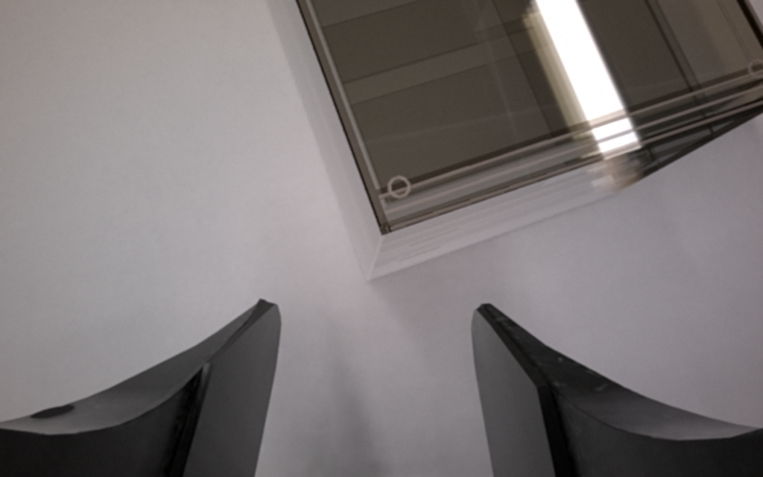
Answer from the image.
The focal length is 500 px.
> how much do we shift the wrist sideways to center the fingers on point (x=720, y=286)
I need it in millimetres. Positive means right.
169
> You're trying to reach point (x=419, y=399). Move left or right?
right
> From the jaws, how far left or right is point (x=644, y=274)? I need it in millimetres. Use signs: + is right.
131
